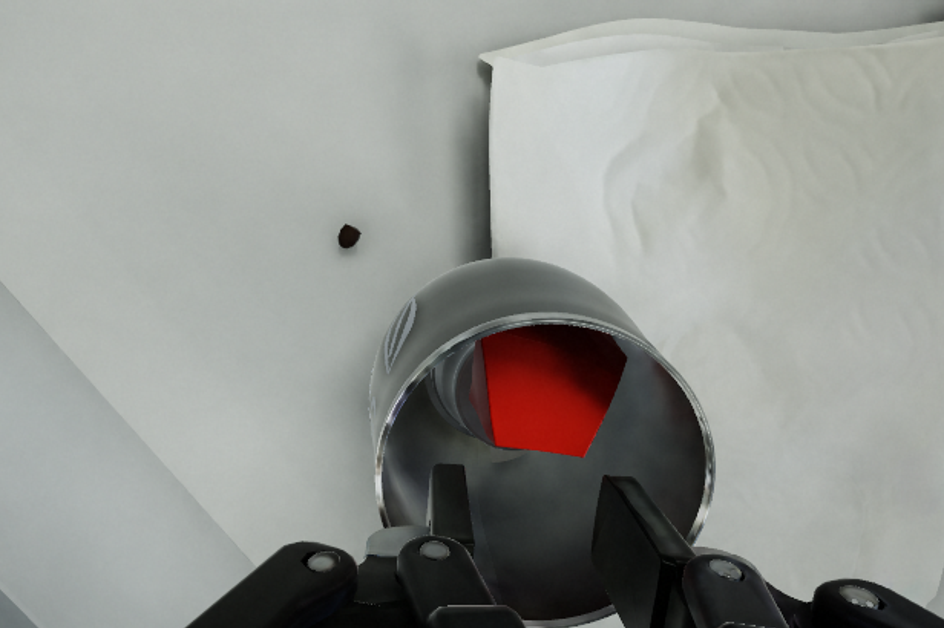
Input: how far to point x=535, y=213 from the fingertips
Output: Roughly 12.0 centimeters
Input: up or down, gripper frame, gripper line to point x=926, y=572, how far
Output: Down 7.8 centimeters
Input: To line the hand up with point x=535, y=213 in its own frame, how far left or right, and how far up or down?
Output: Right 1.7 centimeters, up 5.7 centimeters
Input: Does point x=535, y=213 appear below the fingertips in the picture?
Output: No
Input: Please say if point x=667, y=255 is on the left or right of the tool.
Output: Right
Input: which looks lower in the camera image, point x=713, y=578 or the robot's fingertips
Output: Point x=713, y=578
